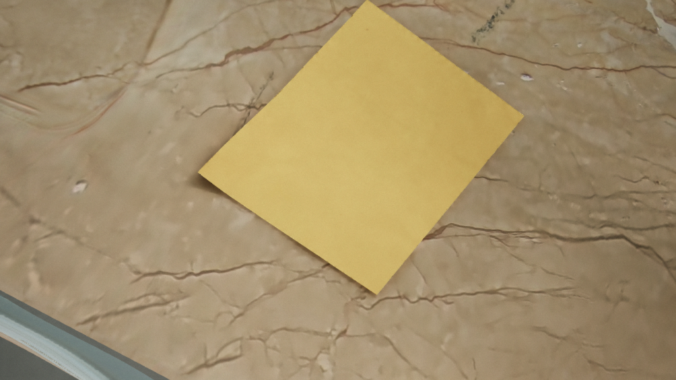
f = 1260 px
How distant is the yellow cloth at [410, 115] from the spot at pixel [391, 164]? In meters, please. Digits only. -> 0.039
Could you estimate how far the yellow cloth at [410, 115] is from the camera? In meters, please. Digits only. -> 0.892
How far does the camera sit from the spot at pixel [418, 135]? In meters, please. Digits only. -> 0.889
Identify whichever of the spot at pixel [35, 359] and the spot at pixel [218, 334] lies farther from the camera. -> spot at pixel [35, 359]
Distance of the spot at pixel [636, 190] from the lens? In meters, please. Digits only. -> 0.877
